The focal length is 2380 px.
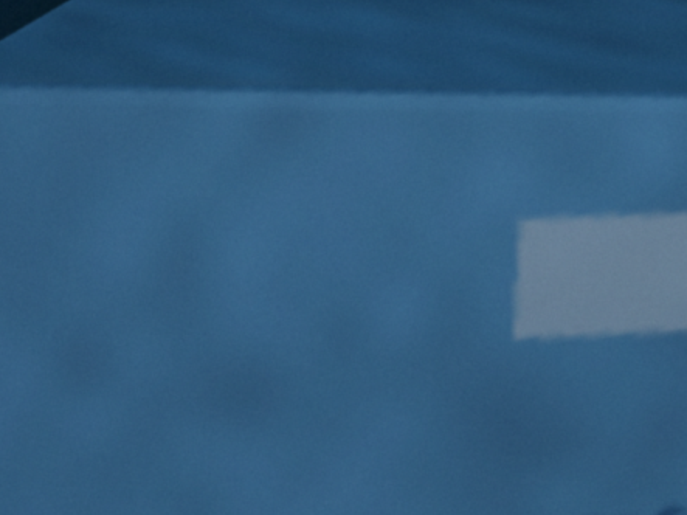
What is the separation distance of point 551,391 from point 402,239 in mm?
11

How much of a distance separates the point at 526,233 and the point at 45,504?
0.098ft

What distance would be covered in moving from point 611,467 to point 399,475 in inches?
0.45

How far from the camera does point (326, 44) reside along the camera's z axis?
144mm

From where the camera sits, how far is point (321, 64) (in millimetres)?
134

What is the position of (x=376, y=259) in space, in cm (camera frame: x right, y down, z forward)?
(0.2, 0.0, 12.6)

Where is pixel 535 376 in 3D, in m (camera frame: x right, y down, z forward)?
(0.010, 0.006, 0.127)

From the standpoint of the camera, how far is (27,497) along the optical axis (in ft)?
0.43

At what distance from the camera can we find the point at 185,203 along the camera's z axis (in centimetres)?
12.6

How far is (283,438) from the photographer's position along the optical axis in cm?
12.9

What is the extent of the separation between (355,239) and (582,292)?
1.2 centimetres

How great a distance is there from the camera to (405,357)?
0.418 feet

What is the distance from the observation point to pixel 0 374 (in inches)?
5.07

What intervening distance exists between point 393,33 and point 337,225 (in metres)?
0.03

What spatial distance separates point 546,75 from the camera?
0.13 metres

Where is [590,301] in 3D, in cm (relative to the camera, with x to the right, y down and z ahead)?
(1.3, 0.2, 12.6)

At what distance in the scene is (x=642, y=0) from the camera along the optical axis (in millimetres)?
171
